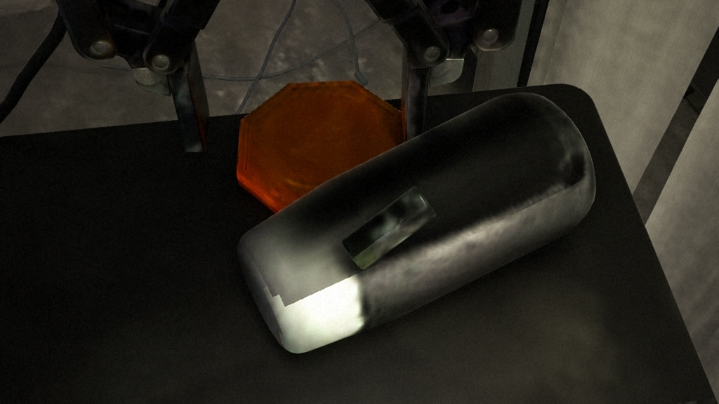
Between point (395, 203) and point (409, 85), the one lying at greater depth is point (409, 85).
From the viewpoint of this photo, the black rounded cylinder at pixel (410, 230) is 20.8 cm away.
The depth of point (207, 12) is 23.6 cm.
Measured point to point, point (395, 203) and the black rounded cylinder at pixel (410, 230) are 0.8 cm apart.
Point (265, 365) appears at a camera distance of 25.8 cm.
